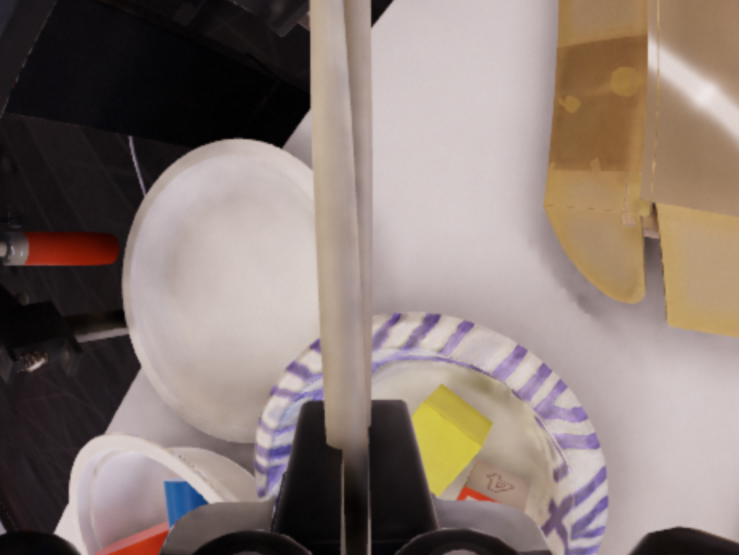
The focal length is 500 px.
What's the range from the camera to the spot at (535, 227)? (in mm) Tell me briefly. Estimated at 198 mm.
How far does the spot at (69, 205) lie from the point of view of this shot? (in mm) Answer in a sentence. The depth is 1424 mm.
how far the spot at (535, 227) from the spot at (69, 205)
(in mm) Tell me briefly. 1620 mm
